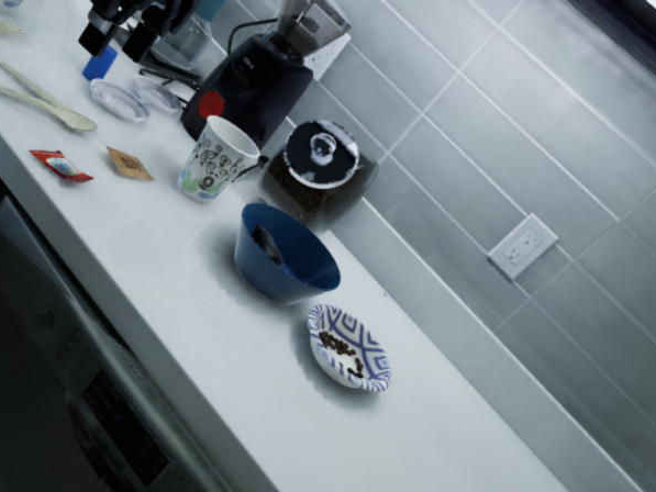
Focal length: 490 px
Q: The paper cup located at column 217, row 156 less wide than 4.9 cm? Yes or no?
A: no
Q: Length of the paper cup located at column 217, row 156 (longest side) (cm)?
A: 13
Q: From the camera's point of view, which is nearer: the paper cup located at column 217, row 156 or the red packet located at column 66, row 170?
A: red packet
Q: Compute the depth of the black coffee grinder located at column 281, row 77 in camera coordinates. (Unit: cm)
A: 88
